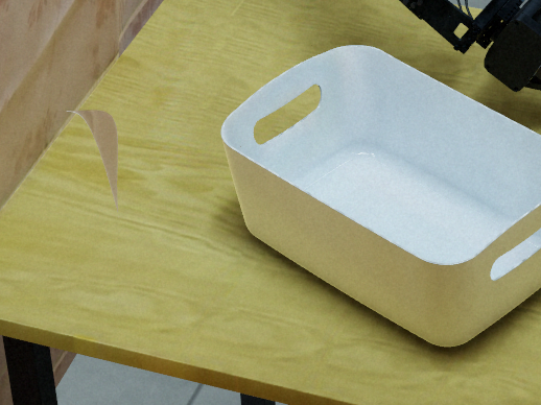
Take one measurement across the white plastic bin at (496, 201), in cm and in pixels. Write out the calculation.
Physical span ≈ 22.3 cm
Edge pixels: (342, 291), (449, 87)
Span in the image = sqrt((449 - 342)^2 + (291 - 87)^2) = 230 px
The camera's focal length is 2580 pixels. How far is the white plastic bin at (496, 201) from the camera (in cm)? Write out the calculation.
Depth = focal length * physical span / span in the image = 2580 * 22.3 / 230 = 250.1 cm
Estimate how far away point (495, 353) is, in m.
2.270
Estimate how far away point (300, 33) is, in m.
2.668
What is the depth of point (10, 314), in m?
2.345
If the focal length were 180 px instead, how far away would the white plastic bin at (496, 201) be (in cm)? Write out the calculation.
Depth = focal length * physical span / span in the image = 180 * 22.3 / 230 = 17.5 cm
